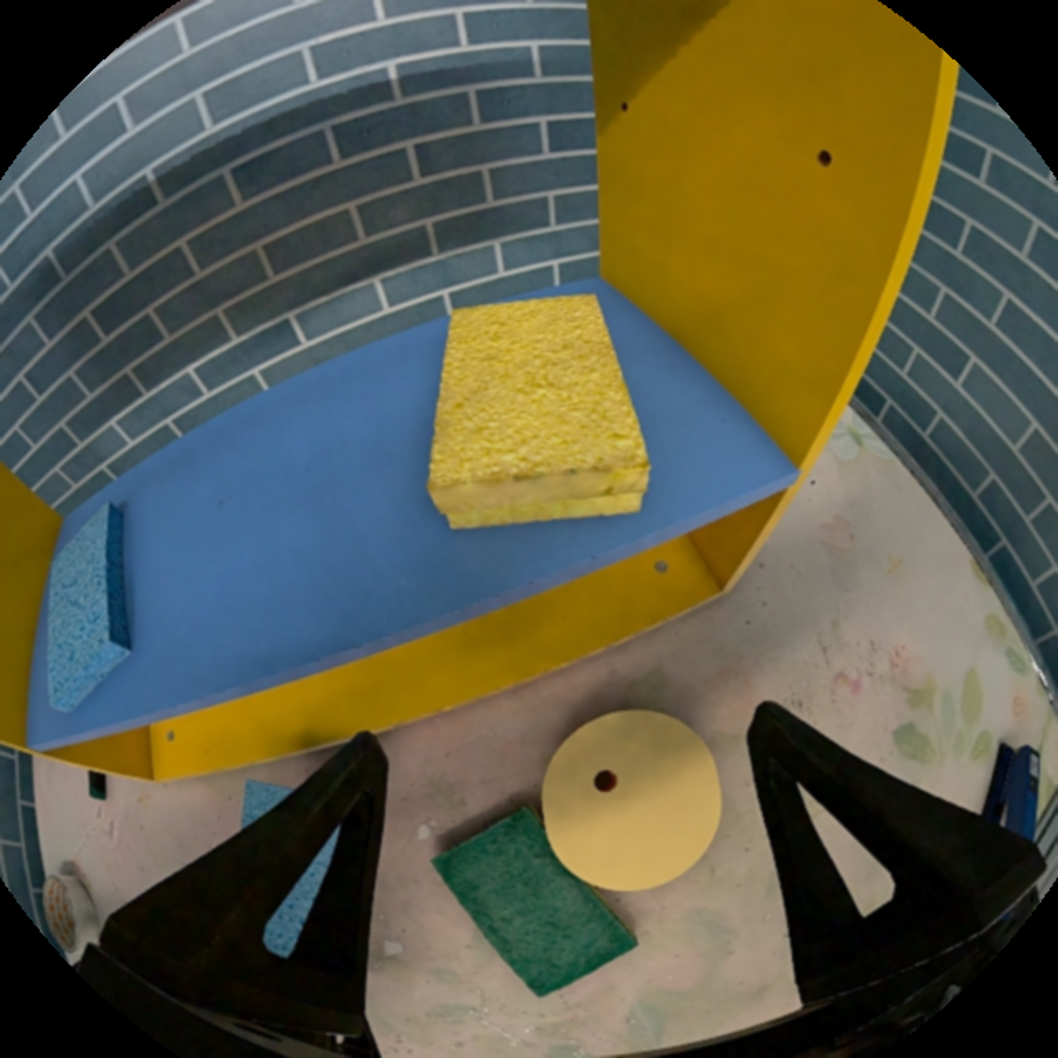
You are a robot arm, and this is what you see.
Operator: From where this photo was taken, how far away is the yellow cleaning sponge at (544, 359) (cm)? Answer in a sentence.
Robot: The range from the camera to the yellow cleaning sponge at (544, 359) is 18 cm.
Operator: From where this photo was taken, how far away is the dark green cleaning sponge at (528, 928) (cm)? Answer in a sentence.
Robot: The range from the camera to the dark green cleaning sponge at (528, 928) is 18 cm.
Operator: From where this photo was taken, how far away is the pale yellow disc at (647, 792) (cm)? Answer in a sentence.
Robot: The range from the camera to the pale yellow disc at (647, 792) is 20 cm.
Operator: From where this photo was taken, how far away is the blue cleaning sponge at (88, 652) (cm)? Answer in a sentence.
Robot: The range from the camera to the blue cleaning sponge at (88, 652) is 14 cm.
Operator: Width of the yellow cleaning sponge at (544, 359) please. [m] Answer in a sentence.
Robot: The breadth of the yellow cleaning sponge at (544, 359) is about 0.08 m.
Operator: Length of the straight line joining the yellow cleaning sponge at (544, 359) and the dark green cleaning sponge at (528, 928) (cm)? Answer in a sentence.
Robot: The yellow cleaning sponge at (544, 359) and the dark green cleaning sponge at (528, 928) sit about 30 cm from each other.
